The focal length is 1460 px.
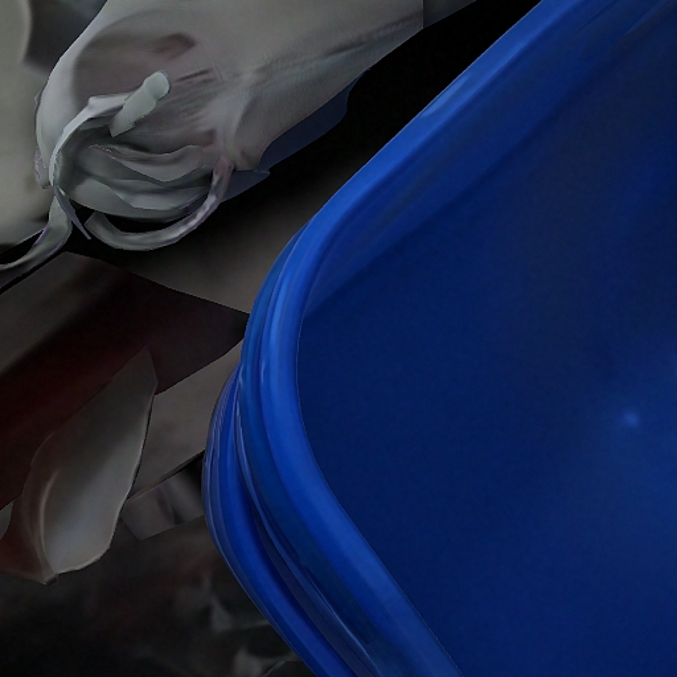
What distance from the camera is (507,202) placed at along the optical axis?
907 millimetres

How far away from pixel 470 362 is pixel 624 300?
0.11 metres

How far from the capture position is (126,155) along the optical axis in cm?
71.0

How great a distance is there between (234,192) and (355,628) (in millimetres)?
244

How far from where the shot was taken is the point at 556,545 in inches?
34.76

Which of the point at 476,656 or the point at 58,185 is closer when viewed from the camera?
the point at 58,185

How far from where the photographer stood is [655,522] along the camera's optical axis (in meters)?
0.91

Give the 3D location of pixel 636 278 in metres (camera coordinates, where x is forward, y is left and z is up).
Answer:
(0.919, -0.188, 0.038)

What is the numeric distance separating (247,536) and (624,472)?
271 mm

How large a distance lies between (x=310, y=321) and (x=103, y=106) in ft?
0.69

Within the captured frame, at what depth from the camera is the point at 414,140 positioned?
676 mm

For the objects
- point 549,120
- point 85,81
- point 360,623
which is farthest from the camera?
point 549,120

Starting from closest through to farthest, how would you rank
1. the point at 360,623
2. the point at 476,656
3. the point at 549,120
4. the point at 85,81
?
the point at 360,623, the point at 85,81, the point at 476,656, the point at 549,120

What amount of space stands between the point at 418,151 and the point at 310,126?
10.8 centimetres

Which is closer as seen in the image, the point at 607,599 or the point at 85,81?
the point at 85,81

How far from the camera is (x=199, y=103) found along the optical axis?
739 millimetres

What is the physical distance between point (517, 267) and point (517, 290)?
1.4 centimetres

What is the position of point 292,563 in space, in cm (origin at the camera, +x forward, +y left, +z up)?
(73.2, 2.3, -11.3)

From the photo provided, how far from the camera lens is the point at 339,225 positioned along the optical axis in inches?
25.83

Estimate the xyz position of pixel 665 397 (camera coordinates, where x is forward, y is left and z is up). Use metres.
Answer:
(0.920, -0.206, -0.037)

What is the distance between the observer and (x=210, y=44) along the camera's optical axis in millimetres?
751

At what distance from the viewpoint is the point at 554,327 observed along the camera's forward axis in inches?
35.57

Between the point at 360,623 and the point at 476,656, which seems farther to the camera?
the point at 476,656
